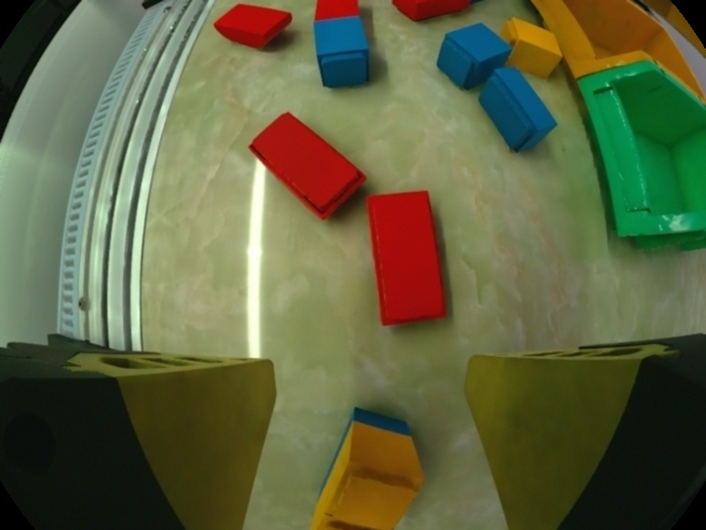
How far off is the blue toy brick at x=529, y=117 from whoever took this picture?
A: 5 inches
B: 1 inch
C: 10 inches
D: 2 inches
A

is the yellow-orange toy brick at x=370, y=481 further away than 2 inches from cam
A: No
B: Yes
B

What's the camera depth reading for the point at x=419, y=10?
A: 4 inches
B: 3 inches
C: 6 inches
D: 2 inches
C

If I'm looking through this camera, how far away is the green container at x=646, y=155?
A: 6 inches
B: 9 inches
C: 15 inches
A

